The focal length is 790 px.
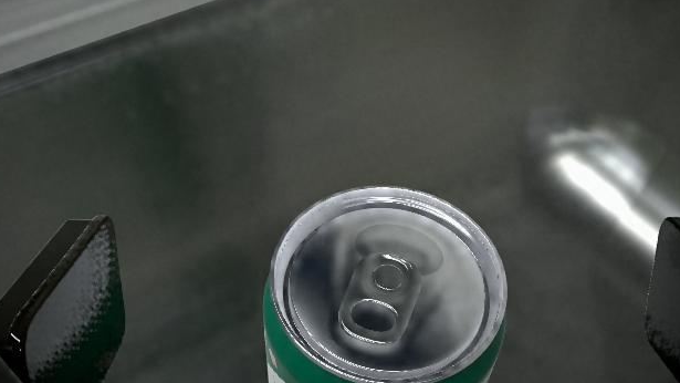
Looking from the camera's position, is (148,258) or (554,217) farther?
(554,217)

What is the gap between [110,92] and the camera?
21.0 centimetres

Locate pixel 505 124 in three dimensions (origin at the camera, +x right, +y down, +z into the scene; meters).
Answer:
(0.067, -0.027, 0.318)

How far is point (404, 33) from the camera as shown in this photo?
259 mm

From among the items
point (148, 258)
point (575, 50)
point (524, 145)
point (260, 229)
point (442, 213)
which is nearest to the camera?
point (442, 213)

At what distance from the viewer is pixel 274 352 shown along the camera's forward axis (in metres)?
0.177

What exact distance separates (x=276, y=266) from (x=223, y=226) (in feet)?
0.283

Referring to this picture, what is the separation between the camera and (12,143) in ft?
0.666

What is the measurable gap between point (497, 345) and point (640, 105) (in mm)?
170

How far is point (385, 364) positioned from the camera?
167mm

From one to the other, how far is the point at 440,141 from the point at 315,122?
6.3 centimetres

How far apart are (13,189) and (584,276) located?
0.679 feet

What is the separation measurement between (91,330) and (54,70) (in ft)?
0.351

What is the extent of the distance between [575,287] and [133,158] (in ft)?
0.569

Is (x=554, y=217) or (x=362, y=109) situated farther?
(x=554, y=217)

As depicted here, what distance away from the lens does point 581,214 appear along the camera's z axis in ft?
1.054

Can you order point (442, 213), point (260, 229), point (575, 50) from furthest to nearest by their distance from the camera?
point (575, 50) → point (260, 229) → point (442, 213)

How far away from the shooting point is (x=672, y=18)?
0.283 m

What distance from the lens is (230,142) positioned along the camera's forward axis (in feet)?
0.800

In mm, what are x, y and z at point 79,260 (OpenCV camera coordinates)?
(-36, 9, 107)

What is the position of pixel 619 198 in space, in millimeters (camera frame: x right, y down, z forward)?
(113, 3, 319)

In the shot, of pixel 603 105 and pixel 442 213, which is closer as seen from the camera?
pixel 442 213

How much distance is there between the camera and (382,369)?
0.545 feet
